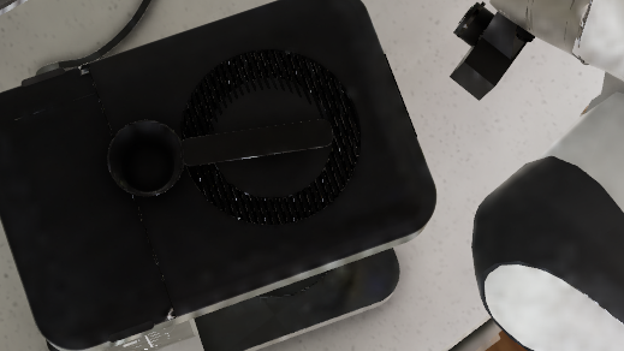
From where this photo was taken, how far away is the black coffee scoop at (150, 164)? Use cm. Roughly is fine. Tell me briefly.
In camera coordinates, the black coffee scoop at (150, 164) has a depth of 102 cm.
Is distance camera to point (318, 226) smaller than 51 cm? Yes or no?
no
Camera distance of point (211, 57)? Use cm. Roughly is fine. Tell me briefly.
In this image, the depth of point (211, 57) is roughly 105 cm.
